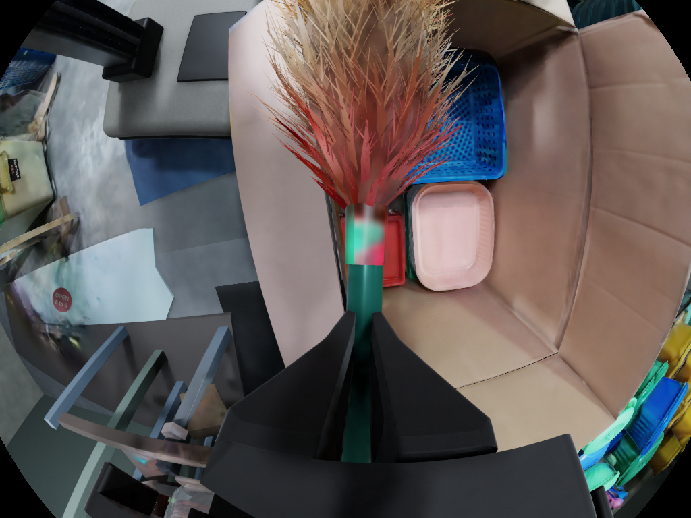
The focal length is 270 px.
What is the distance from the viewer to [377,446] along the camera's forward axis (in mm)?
78

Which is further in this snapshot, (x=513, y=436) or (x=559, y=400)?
(x=559, y=400)

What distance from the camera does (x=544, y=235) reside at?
0.477m

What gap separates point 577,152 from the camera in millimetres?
329

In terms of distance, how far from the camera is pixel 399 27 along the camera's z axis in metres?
0.085

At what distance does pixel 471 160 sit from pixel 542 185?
206 mm

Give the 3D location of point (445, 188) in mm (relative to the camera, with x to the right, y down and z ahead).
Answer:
(275, -194, 684)

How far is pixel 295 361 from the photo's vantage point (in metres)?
0.064

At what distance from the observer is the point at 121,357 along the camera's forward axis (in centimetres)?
98.3

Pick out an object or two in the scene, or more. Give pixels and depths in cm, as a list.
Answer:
- duster (341, 78): 8.6 cm

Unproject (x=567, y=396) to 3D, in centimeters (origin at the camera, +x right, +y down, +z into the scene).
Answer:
(42.2, 26.0, 33.6)

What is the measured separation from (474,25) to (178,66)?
2.206 feet

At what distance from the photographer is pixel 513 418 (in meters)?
0.341

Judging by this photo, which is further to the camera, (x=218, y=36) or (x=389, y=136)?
(x=218, y=36)

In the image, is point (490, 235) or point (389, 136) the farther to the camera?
point (490, 235)

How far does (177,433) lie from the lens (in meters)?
0.455

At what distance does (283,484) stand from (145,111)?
0.807m

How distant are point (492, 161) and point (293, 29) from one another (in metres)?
0.595
